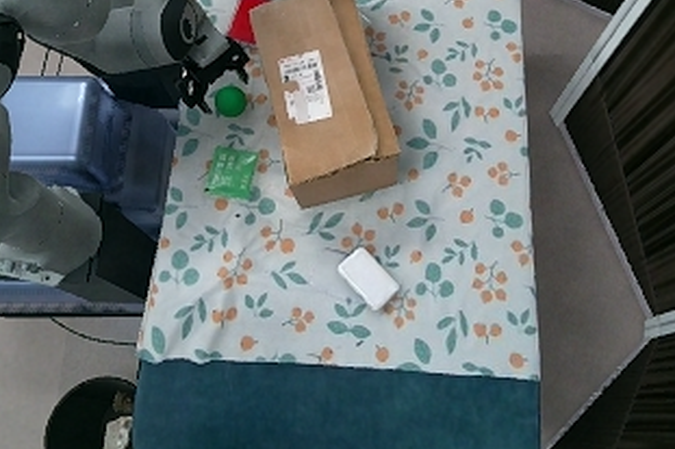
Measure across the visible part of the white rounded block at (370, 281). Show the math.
True size ≈ 10.9 cm
Endpoints: (348, 256), (388, 301)
Size in the image = √((388 - 348)² + (301 - 256)²) = 60 px
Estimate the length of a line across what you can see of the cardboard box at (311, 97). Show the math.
True size ≈ 19.2 cm
Endpoints: (271, 108), (377, 80)
Size in the image = √((377 - 271)² + (108 - 80)²) = 110 px
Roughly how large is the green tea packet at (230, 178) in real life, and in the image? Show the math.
True size ≈ 9.6 cm
Endpoints: (226, 197), (237, 150)
Size in the image = √((237 - 226)² + (197 - 150)²) = 48 px
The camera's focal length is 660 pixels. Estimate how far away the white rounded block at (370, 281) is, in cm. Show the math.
Distance = focal length × true size / size in the image = 660 × 10.9 / 60 = 119.9 cm
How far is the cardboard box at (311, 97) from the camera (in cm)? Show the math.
Distance = focal length × true size / size in the image = 660 × 19.2 / 110 = 115.2 cm
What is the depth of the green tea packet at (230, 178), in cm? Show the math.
Distance = focal length × true size / size in the image = 660 × 9.6 / 48 = 132.0 cm
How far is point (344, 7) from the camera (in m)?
1.215
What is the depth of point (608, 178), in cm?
193.5
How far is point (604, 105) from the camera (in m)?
1.831
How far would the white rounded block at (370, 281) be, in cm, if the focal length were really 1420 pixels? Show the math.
Distance = focal length × true size / size in the image = 1420 × 10.9 / 60 = 258.0 cm
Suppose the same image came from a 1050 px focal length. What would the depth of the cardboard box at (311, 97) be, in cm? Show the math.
Distance = focal length × true size / size in the image = 1050 × 19.2 / 110 = 183.3 cm
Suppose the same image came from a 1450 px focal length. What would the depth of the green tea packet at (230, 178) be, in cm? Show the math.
Distance = focal length × true size / size in the image = 1450 × 9.6 / 48 = 290.0 cm
